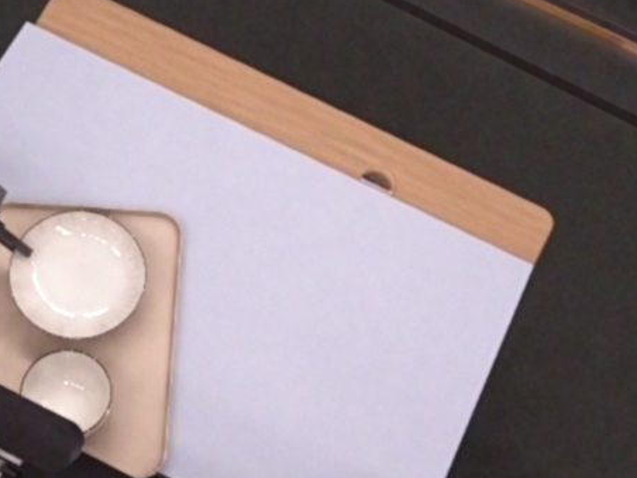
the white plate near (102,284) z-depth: 2.58 m
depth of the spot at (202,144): 2.71 m
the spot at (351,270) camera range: 2.65 m
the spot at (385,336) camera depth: 2.62 m
